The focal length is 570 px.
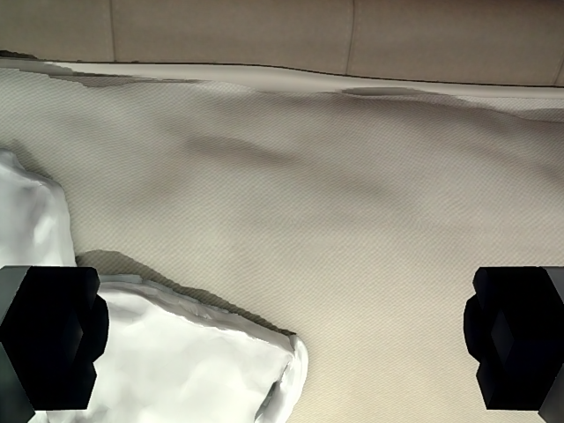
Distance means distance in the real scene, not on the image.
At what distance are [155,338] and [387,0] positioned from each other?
38.6cm

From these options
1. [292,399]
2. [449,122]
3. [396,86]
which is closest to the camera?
[292,399]

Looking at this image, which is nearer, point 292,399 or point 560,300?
point 560,300

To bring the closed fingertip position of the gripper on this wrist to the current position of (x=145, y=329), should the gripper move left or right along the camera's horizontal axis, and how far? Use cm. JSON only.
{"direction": "left", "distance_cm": 10.0}

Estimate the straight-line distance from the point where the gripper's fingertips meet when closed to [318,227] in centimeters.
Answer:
37.6

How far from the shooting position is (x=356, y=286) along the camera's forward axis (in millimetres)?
478

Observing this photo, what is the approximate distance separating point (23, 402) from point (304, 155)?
44.5 cm

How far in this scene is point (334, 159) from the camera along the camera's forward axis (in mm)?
521

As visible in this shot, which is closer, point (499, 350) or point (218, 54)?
point (499, 350)

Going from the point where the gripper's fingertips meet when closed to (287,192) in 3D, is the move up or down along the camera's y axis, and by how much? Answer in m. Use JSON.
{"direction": "up", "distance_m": 0.030}

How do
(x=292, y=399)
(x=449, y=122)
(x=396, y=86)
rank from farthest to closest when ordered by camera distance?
(x=396, y=86)
(x=449, y=122)
(x=292, y=399)

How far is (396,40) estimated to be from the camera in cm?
56.4

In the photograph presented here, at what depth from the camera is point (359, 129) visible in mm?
539

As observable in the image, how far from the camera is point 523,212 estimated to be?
0.50 metres

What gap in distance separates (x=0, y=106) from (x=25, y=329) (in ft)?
1.53

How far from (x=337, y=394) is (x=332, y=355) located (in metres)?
0.05

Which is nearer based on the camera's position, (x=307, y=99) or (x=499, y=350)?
(x=499, y=350)

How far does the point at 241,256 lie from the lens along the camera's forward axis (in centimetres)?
46.0

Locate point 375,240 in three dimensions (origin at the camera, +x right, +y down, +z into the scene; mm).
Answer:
(79, 24, 477)

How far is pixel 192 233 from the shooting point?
0.46 meters

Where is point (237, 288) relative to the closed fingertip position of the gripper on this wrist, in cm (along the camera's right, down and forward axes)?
(-3.7, 5.0, 36.4)

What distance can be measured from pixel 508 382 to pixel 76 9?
526 millimetres

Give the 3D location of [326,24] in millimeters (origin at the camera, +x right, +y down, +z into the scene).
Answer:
(43, -182, 548)

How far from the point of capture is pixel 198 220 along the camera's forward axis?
18.09 inches

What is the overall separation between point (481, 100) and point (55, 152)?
0.43m

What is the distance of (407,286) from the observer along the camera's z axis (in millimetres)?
485

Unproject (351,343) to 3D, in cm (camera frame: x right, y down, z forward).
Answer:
(6.0, 11.5, 49.3)
